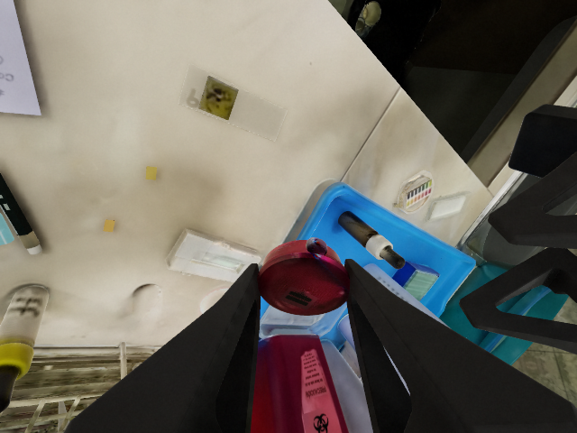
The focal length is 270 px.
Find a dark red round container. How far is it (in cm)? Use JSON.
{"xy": [294, 289], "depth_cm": 10.7}
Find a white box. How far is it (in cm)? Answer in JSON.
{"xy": [243, 255], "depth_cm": 24.7}
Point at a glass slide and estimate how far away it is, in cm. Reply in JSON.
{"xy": [199, 83], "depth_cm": 17.5}
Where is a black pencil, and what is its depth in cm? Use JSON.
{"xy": [21, 230], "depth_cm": 16.4}
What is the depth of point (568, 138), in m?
0.163
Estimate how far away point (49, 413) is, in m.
0.250
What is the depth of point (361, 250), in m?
0.348
